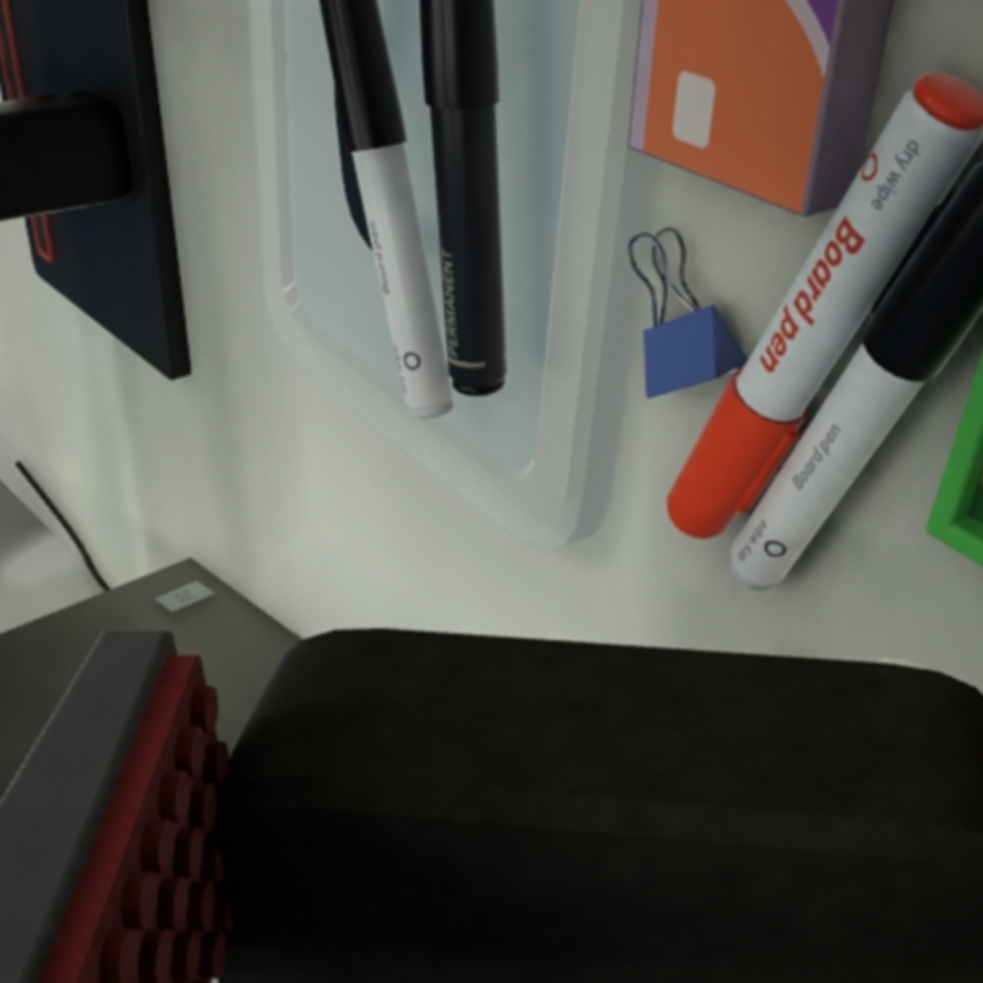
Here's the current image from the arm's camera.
Question: Gripper tips nearest to the white marker at (386, 190) or the blue binder clip at (688, 338)?
Answer: That's the blue binder clip.

Question: Straight-line distance, gripper fingertips to the red white marker at (796, 347)?
Answer: 206 mm.

